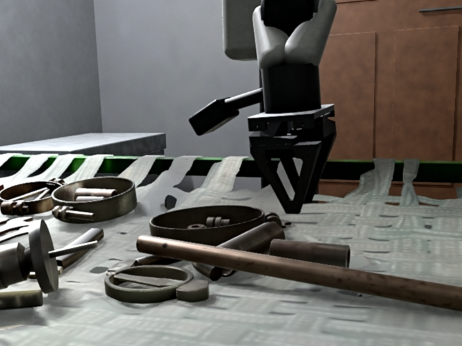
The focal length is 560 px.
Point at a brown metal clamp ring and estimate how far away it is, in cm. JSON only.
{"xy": [12, 205], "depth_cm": 86.4}
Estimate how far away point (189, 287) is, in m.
0.51
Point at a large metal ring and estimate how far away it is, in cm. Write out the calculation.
Pixel: (79, 214)
Edge pixels: (52, 205), (136, 194)
Size in the image = √((136 - 52)² + (205 - 194)²) = 85 px
Real size ≈ 12.7 cm
Depth = focal length · real size / size in the image = 560 · 12.7 / 85 = 83.7 cm
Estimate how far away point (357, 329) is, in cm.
42.3
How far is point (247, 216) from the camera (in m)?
0.74
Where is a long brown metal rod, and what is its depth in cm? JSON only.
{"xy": [241, 262], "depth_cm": 54.5}
